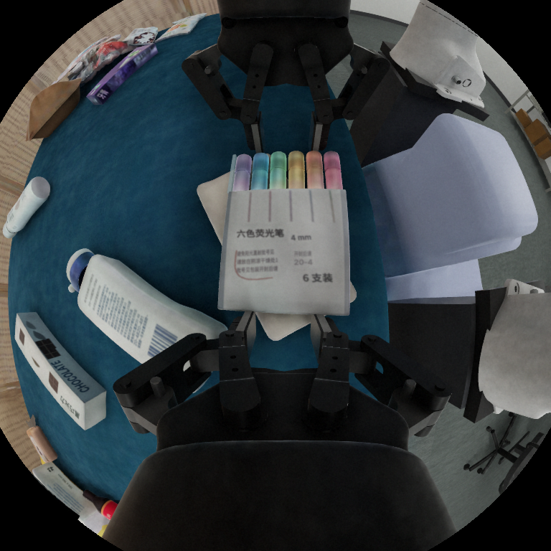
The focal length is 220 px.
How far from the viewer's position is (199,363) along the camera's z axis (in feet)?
0.343

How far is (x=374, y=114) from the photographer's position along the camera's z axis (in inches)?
13.83

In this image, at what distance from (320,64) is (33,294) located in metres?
0.488

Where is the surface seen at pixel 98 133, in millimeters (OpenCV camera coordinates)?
(-308, -246, 228)

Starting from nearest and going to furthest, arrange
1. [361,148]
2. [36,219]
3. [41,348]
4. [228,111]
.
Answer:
[228,111], [41,348], [36,219], [361,148]

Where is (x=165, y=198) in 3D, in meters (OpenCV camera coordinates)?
(-0.120, -0.084, 0.205)

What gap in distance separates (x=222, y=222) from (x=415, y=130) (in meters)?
0.468

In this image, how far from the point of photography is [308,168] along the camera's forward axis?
16.4 cm

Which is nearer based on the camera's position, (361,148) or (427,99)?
(427,99)

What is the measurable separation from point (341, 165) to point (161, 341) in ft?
0.778

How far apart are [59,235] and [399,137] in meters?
0.677

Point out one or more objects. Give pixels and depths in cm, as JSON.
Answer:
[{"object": "long white box", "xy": [74, 399], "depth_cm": 14.2}, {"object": "multicolored highlighter pack", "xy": [262, 227], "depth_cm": 15.7}, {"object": "purple box", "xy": [102, 102], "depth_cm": 23.5}]

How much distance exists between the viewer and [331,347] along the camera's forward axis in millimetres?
90

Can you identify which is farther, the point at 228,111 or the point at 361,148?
the point at 361,148

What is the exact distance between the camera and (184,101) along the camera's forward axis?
0.223 metres

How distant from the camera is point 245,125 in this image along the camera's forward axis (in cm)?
14.4

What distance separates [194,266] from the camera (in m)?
0.196

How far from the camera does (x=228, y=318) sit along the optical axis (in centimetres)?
19.0
